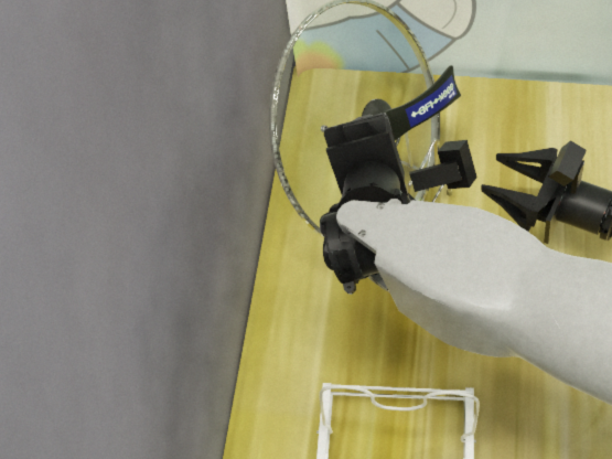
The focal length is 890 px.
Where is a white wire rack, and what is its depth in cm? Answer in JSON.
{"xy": [325, 409], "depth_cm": 105.2}
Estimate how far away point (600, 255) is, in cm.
119.3
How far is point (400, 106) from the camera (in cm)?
106.1
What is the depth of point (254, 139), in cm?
112.9
